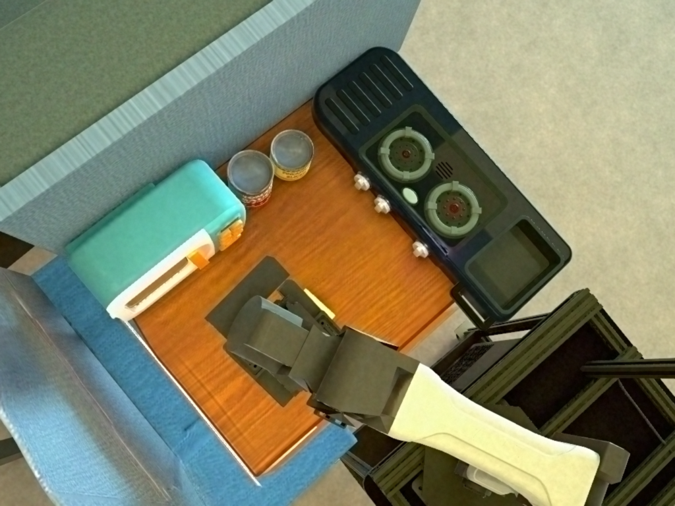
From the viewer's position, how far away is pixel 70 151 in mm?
680

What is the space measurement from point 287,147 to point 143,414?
56.2 cm

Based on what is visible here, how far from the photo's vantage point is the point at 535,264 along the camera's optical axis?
105.7 centimetres

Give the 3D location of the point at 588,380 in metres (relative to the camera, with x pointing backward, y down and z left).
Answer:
(-1.076, 0.210, -0.415)

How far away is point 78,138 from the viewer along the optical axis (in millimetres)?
684

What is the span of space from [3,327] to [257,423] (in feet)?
1.255

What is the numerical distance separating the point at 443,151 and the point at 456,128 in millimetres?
43

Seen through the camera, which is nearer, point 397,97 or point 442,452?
point 442,452

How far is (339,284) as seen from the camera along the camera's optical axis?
1014 mm

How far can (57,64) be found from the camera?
0.707 meters

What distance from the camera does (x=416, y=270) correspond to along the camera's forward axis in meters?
1.036

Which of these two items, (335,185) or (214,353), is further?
(335,185)

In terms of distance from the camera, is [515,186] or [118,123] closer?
[118,123]

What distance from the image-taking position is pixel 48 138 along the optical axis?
2.268 feet

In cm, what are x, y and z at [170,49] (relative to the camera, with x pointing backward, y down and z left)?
(-72.9, -22.8, 18.7)

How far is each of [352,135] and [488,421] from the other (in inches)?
22.70

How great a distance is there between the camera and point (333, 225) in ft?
3.378

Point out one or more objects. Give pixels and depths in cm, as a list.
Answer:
- dark toy stove (461, 206): 101.9 cm
- tomato sauce can (258, 180): 95.2 cm
- pineapple can (291, 146): 99.3 cm
